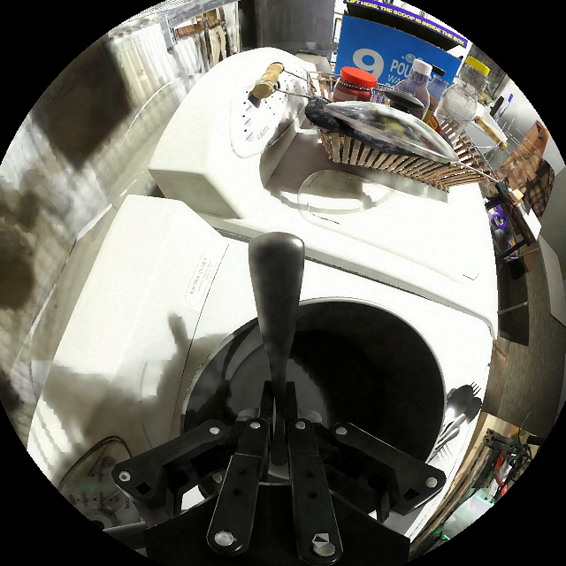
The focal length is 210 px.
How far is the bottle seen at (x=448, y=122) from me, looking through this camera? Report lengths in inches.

7.1

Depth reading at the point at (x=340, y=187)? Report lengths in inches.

10.5

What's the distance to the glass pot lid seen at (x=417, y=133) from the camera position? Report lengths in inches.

5.7

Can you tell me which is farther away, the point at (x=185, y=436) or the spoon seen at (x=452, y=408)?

spoon seen at (x=452, y=408)

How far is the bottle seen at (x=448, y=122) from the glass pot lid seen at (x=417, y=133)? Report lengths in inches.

6.0

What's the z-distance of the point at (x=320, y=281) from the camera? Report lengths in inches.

9.5

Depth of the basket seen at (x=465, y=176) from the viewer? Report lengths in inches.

8.6

